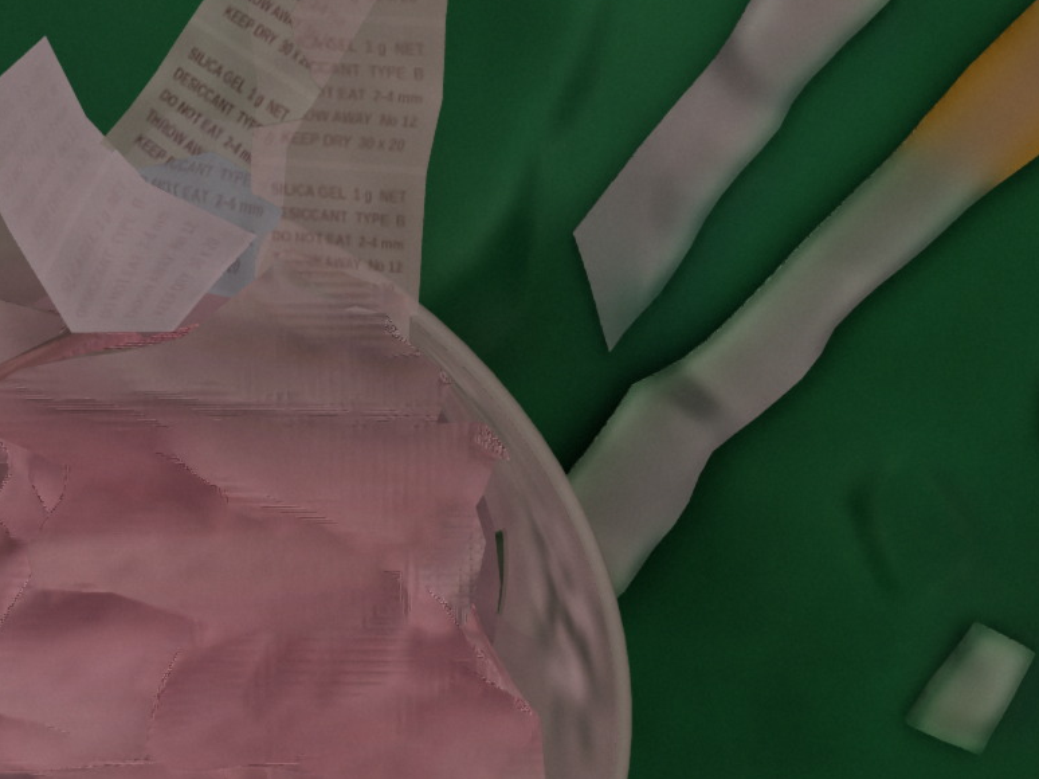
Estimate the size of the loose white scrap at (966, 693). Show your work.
Actual size: about 3.5 cm
Endpoints: (941, 739), (1000, 633)
Size in pixels = sqrt((1000 - 941)^2 + (739 - 633)^2) = 121 px
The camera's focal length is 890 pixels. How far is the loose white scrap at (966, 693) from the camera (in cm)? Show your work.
Depth = focal length * actual size / size in pixels = 890 * 3.5 / 121 = 25.7 cm
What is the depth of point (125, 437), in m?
0.140
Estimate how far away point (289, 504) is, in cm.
15.3
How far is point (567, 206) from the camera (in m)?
0.217
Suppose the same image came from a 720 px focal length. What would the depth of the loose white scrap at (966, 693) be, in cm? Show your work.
Depth = focal length * actual size / size in pixels = 720 * 3.5 / 121 = 20.8 cm
